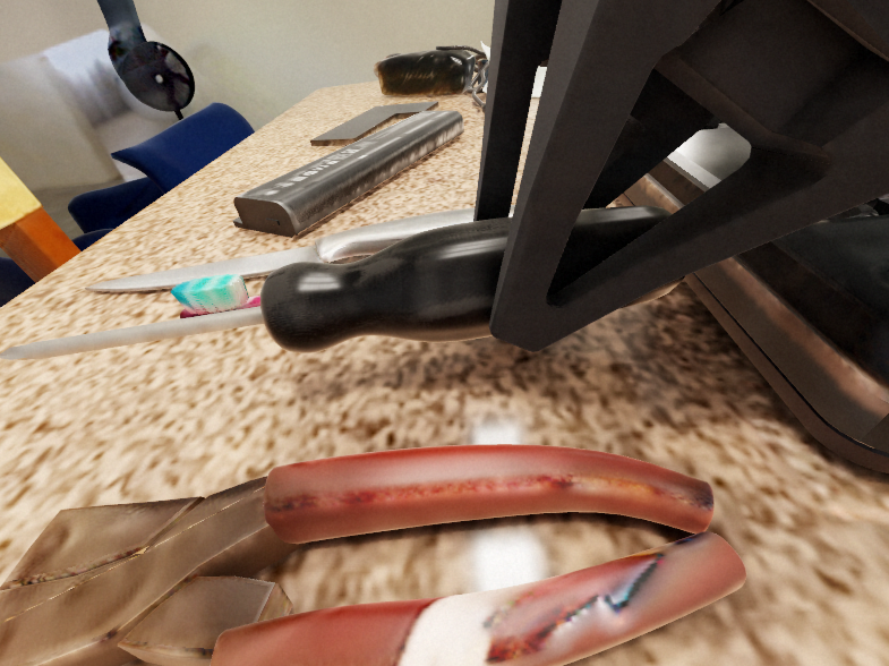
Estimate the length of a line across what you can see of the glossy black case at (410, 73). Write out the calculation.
Physical span ≈ 14.4 cm
Endpoints: (374, 73), (473, 73)
Span in the image = 473 − 374 = 99 px
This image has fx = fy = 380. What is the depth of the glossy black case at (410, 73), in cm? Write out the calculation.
Depth = focal length × physical span ÷ span in the image = 380 × 14.4 ÷ 99 = 55.3 cm
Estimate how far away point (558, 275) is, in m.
0.093
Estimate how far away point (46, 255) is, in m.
0.534
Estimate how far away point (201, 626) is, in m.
0.065
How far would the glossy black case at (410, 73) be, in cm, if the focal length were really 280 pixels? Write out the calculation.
Depth = focal length × physical span ÷ span in the image = 280 × 14.4 ÷ 99 = 40.7 cm
